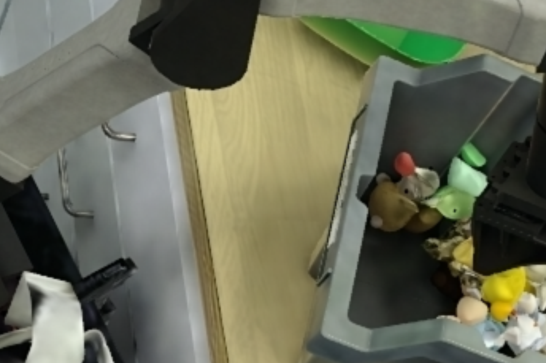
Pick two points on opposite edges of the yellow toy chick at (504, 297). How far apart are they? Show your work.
Actual size ≈ 3.3 cm
Endpoints: (500, 272), (507, 316)
Size in pixels = sqrt((507 - 500)^2 + (316 - 272)^2) = 45 px
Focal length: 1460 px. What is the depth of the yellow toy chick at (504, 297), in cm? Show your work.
Distance from the camera = focal length * actual size / size in pixels = 1460 * 3.3 / 45 = 107.1 cm
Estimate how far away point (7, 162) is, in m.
1.053
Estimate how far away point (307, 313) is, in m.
1.180
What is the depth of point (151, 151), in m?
1.301
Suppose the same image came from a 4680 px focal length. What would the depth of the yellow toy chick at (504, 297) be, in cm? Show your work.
Distance from the camera = focal length * actual size / size in pixels = 4680 * 3.3 / 45 = 343.2 cm
